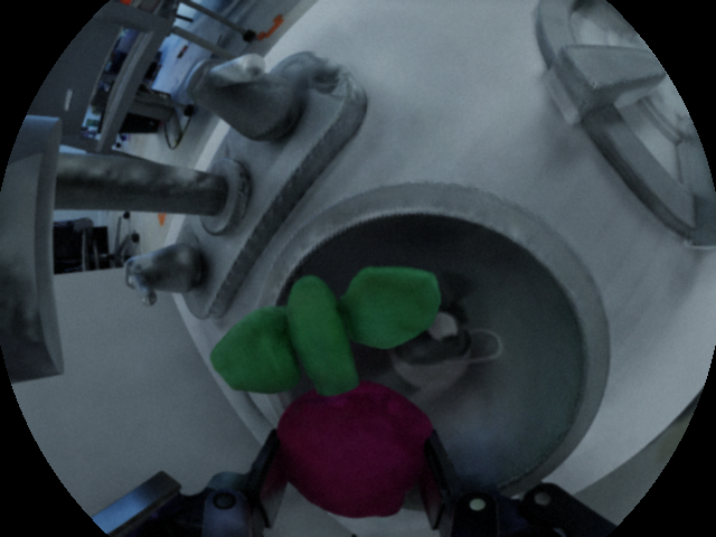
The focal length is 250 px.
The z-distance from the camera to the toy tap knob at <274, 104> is 7.1 cm.
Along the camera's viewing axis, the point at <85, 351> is 8.7 cm out.
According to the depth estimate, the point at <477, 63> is 6.5 cm from the camera.
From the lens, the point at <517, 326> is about 10.0 cm away.
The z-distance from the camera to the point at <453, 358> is 13.4 cm.
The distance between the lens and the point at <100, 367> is 9.1 cm.
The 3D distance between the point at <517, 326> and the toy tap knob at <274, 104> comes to 13.6 cm.
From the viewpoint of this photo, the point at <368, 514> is 6.2 cm away.
